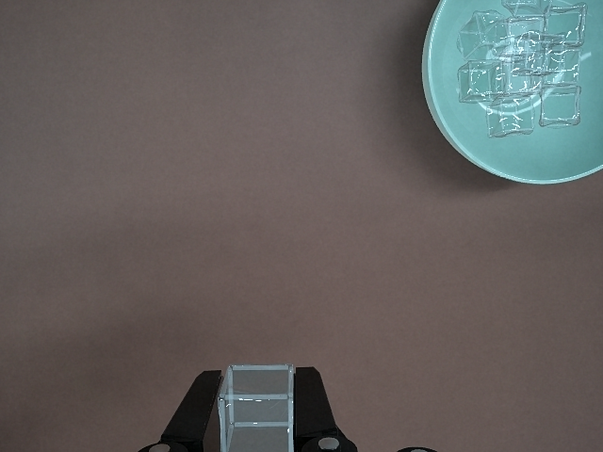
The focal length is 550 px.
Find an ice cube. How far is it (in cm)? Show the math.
Location: (520, 117)
Endpoints: (486, 118), (534, 115)
Span in pixels = sqrt((534 - 486)^2 + (118 - 115)^2) = 48 px
Real span ≈ 2.8 cm
Depth = focal length * real span / span in pixels = 550 * 2.8 / 48 = 32.1 cm
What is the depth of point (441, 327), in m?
0.382
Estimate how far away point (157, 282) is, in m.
0.372
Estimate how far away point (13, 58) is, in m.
0.345
